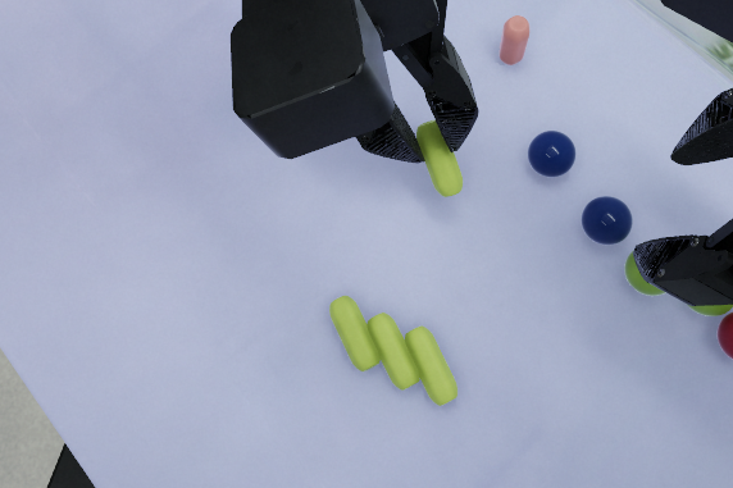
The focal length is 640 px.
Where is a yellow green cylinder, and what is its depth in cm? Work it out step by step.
Position in the image: (444, 181)
Edge pixels: (427, 121), (452, 195)
Size in pixels = sqrt((452 - 427)**2 + (195 - 121)**2) = 78 px
Physical size ~ 5.3 cm
Depth = focal length * physical size / size in pixels = 640 * 5.3 / 78 = 43.5 cm
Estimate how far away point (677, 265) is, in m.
0.317
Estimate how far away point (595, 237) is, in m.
0.445
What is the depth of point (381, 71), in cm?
21.4
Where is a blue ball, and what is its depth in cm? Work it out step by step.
Position in the image: (606, 223)
Edge pixels: (580, 220), (632, 220)
Size in pixels = 632 - 580 = 52 px
Physical size ~ 3.4 cm
Depth = focal length * physical size / size in pixels = 640 * 3.4 / 52 = 41.8 cm
